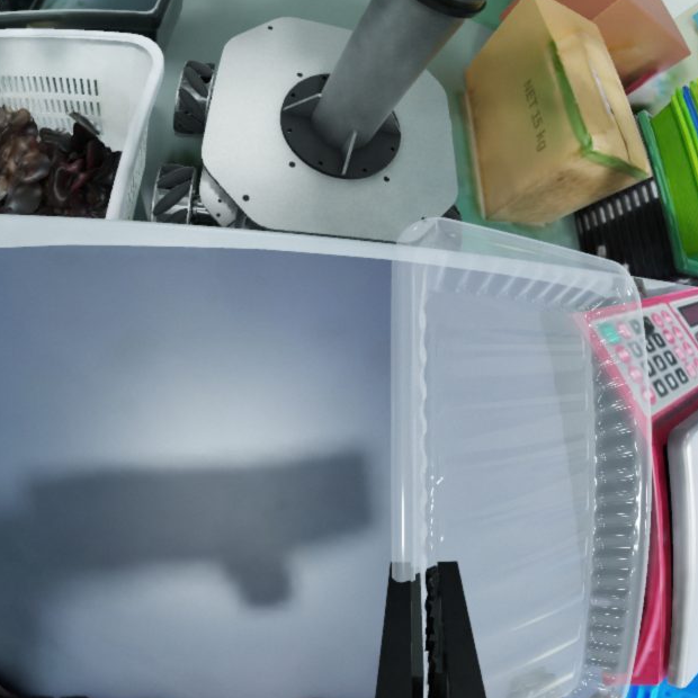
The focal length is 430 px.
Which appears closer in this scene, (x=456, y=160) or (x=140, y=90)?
(x=140, y=90)

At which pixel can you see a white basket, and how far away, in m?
(130, 70), 0.476 m

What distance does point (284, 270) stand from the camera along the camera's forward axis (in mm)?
233

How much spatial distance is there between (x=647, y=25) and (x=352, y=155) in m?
1.298

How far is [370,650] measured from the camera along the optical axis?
0.222 metres

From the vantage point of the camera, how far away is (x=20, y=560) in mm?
166

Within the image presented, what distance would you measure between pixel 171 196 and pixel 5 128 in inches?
14.16

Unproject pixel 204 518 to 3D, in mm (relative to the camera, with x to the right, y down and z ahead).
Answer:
(-76, 89, 204)

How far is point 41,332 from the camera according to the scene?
7.28 inches

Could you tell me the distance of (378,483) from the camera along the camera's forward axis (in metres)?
0.237

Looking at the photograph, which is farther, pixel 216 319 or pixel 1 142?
pixel 1 142

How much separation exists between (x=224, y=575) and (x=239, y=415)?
8.9 centimetres

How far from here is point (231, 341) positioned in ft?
0.720

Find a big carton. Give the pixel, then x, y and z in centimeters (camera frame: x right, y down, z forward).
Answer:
(551,65), at (52.0, -74.4, 86.0)

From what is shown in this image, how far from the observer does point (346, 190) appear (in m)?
0.745

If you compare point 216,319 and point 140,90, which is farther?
point 140,90

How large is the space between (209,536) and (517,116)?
1.257 m

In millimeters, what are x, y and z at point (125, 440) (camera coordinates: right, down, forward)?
(-114, 49, 196)

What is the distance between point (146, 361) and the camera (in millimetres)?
204
